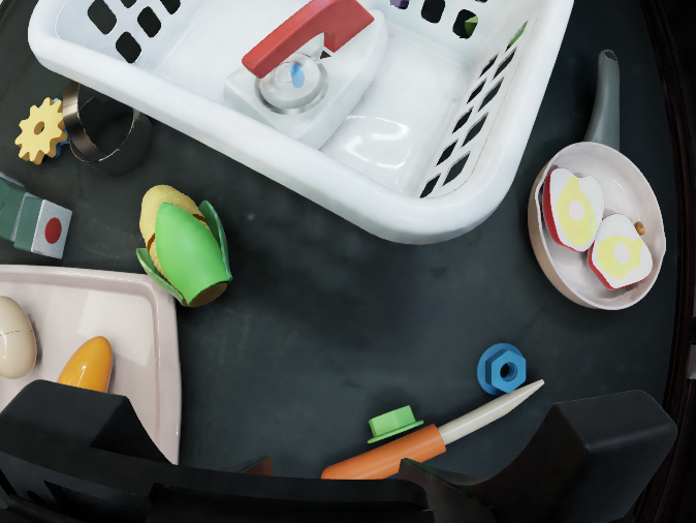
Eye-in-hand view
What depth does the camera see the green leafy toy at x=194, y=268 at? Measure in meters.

0.20 meters.

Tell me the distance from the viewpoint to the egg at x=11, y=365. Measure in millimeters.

Approximately 194 millimeters.

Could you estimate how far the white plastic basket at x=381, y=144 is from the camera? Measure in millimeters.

I'd estimate 255 millimeters.

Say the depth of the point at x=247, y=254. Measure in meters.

I'd say 0.25 meters.

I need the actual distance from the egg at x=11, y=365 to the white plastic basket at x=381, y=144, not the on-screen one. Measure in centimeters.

29 centimeters or so.

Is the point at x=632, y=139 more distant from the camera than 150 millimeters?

Yes.

